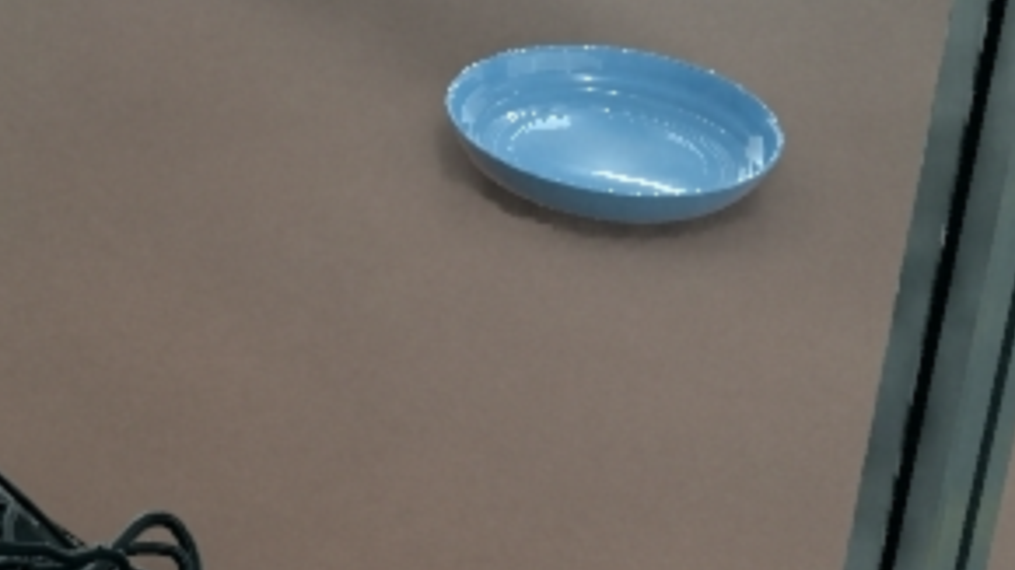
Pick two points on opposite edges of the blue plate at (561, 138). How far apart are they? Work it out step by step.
Physical span ≈ 19.6 cm
Edges: (448, 110), (776, 157)
Span in the image = √((776 - 448)² + (157 - 110)²) = 331 px
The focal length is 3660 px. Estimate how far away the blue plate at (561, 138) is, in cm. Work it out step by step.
Depth = focal length × physical span / span in the image = 3660 × 19.6 / 331 = 216.7 cm
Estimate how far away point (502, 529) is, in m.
1.802
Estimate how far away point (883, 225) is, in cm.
214.4
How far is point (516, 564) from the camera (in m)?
1.776
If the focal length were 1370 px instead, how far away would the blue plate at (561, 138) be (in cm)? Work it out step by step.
Depth = focal length × physical span / span in the image = 1370 × 19.6 / 331 = 81.1 cm
